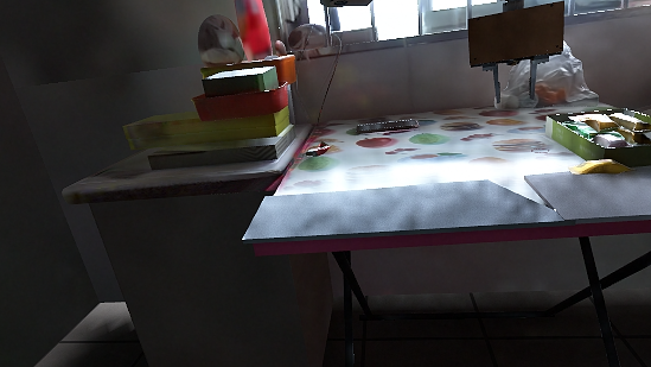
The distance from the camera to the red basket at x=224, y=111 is 94.0 centimeters.
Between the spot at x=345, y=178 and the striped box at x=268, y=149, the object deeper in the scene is the striped box at x=268, y=149.
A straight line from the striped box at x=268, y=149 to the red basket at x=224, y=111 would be 13.9 centimeters long.
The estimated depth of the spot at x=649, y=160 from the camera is 60.0 centimeters.
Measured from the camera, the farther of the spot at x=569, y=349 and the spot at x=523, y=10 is the spot at x=569, y=349.
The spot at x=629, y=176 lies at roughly 57.3 centimeters from the camera.
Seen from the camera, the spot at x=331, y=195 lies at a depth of 66.4 centimeters.
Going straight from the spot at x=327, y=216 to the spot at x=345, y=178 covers 17.0 centimeters.
